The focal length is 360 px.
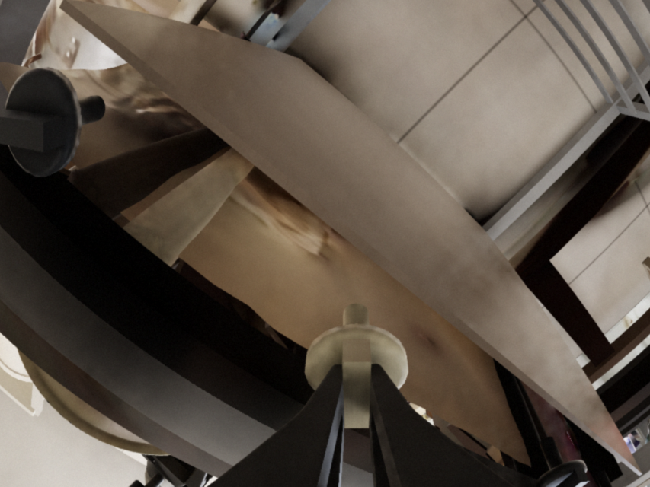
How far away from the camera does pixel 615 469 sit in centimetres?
25.4

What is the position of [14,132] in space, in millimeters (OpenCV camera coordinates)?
(-87, -31, 73)

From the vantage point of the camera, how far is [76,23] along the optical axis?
0.364m

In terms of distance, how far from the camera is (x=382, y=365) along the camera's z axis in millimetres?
108

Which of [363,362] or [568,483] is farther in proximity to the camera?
[568,483]

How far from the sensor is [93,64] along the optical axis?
0.405m

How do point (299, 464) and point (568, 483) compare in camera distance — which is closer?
point (299, 464)

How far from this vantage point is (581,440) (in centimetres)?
31.6

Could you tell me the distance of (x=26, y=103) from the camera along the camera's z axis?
0.078 meters

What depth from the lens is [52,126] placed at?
76mm

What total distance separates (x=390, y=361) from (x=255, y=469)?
65 mm

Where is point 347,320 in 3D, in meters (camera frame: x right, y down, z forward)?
(0.008, 0.029, 0.133)

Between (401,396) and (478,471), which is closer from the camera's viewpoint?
(478,471)

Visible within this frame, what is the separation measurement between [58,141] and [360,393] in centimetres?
11.4

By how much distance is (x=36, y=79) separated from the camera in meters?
0.075

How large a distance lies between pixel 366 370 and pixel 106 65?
54.0 centimetres

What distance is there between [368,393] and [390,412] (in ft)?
0.102
